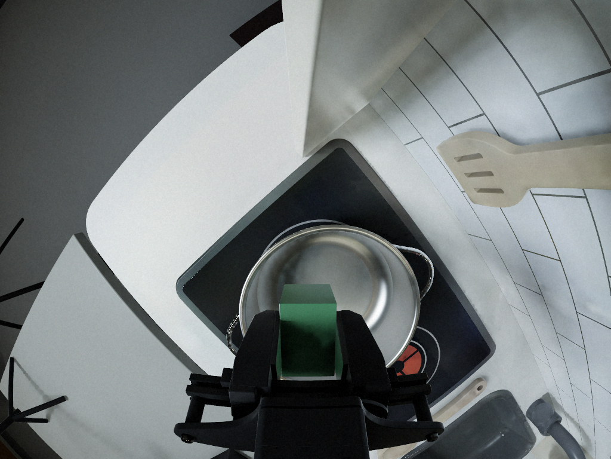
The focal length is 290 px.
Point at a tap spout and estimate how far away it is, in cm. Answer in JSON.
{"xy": [558, 436], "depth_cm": 20.4}
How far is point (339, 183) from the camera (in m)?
0.223
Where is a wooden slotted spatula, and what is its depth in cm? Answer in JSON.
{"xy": [568, 165], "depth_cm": 6.4}
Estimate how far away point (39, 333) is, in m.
0.363
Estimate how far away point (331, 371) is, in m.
0.131
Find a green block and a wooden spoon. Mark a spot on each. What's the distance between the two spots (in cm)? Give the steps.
Green block: at (317, 356), depth ≈ 13.0 cm
Wooden spoon: at (460, 400), depth ≈ 25.1 cm
Gap across the image ≈ 20.6 cm
Depth gap = 25.1 − 13.0 = 12.1 cm
Total distance = √(gap across the image² + depth gap²) = √(20.6² + 12.1²) = 23.9 cm
